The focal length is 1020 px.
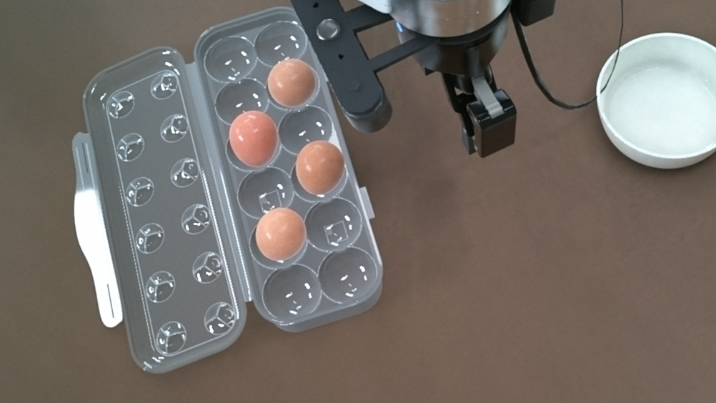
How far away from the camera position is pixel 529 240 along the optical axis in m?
0.845

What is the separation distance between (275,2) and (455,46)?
0.382m

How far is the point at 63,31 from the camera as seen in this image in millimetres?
997

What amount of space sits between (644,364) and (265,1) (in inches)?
19.07

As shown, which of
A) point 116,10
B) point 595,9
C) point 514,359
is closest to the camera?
point 514,359

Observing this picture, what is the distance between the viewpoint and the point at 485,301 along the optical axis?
0.829m

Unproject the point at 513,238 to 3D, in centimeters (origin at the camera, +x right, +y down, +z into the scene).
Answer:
(12.9, 3.1, 84.7)

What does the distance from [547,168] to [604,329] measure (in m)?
0.147

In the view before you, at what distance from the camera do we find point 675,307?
0.806 m

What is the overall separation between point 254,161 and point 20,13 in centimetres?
31.8

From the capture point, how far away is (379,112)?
0.616 metres

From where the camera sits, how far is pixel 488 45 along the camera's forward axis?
648mm

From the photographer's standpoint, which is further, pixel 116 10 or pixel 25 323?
pixel 116 10

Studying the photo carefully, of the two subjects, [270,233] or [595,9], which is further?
[595,9]

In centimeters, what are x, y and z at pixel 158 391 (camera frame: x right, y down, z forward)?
(-16.3, 15.5, 83.6)

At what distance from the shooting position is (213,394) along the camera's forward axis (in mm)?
828

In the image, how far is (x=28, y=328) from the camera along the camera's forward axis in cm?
87.4
